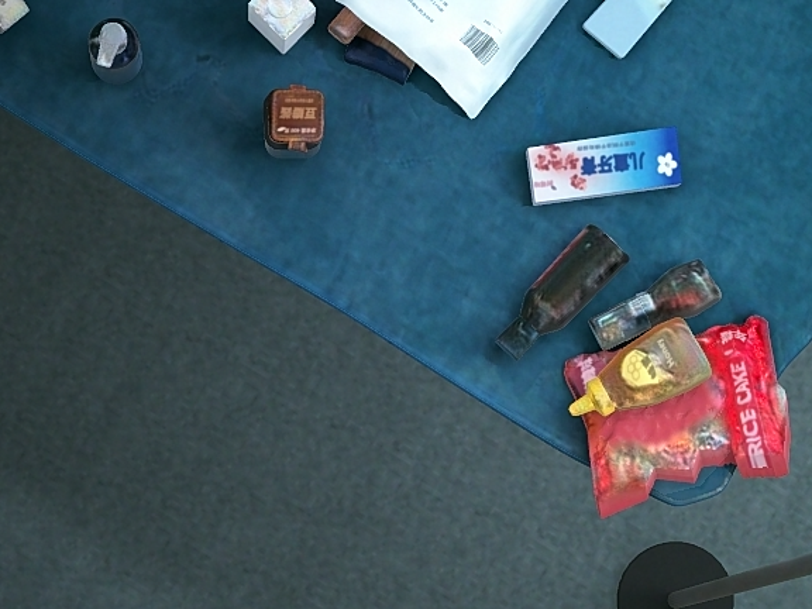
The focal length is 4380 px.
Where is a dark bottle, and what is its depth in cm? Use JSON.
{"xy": [567, 284], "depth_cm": 443.0}
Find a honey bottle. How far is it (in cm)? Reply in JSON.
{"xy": [653, 378], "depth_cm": 441.3}
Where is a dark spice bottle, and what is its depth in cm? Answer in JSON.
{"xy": [678, 288], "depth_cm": 444.0}
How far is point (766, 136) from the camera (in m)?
4.507
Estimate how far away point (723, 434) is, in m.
4.455
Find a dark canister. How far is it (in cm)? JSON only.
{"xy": [288, 106], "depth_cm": 435.5}
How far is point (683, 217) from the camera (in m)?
4.495
